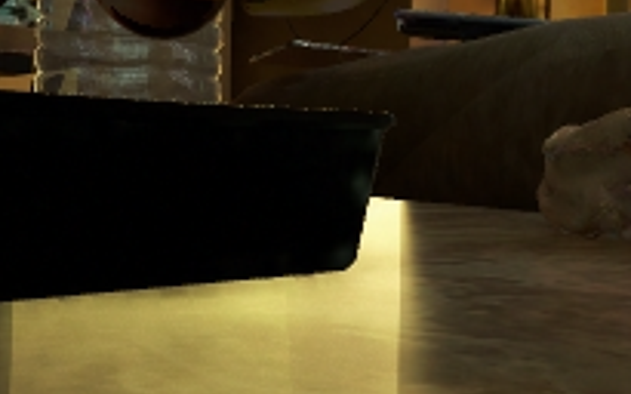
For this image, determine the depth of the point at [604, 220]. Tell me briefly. 0.400 m.
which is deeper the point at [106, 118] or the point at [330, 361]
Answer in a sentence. The point at [106, 118] is the farther one.
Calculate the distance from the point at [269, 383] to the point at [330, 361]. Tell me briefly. Best guess: 0.019 m.
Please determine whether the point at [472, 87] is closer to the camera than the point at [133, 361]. nope
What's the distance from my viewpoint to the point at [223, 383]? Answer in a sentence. I'd say 0.149 m.
